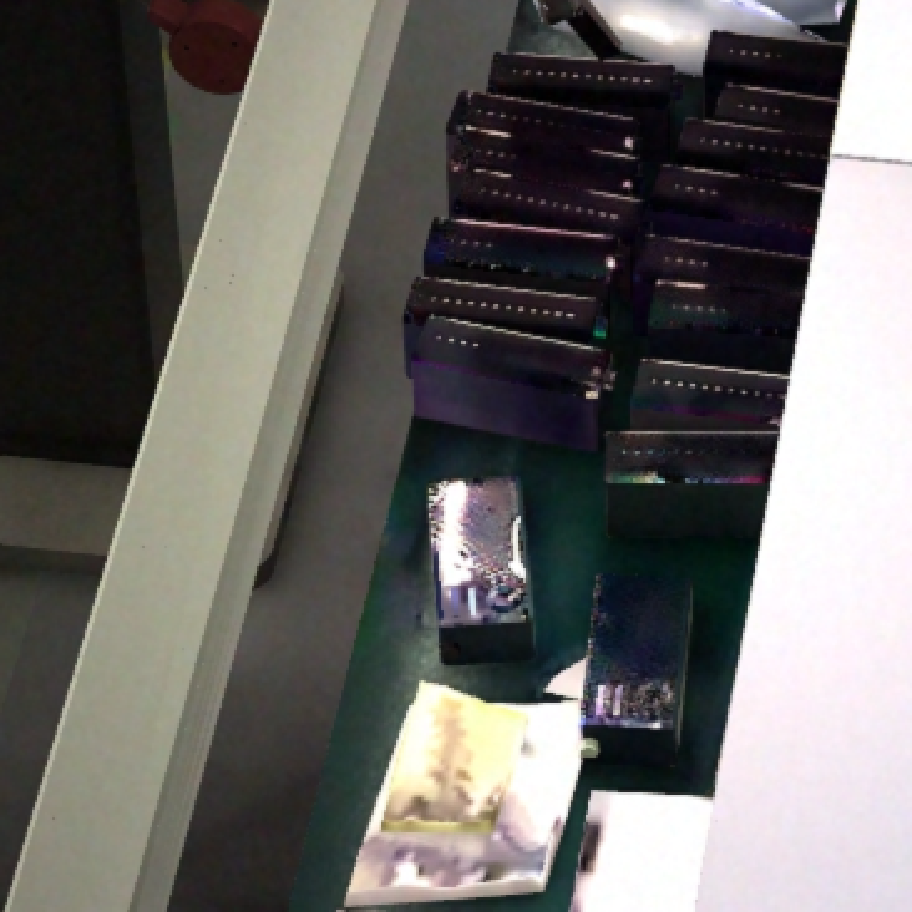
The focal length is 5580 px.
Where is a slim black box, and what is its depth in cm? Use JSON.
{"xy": [584, 213], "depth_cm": 441.3}
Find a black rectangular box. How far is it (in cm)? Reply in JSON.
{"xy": [482, 601], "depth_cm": 415.7}
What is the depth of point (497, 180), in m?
4.437
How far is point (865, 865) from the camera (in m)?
3.369
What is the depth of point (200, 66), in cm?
432.3
